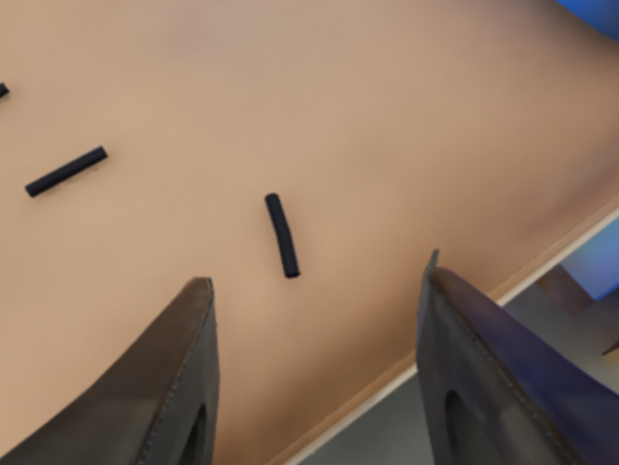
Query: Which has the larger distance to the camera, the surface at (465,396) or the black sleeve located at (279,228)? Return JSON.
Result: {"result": "black sleeve located at (279,228)"}
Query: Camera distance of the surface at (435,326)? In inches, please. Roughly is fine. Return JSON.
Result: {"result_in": 3}
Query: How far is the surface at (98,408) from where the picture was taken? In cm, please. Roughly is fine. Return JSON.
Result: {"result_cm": 5}
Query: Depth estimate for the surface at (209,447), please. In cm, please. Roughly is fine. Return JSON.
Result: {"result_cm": 8}
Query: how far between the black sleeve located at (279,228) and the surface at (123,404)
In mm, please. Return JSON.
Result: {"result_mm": 66}
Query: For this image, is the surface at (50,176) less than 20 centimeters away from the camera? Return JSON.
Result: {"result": true}
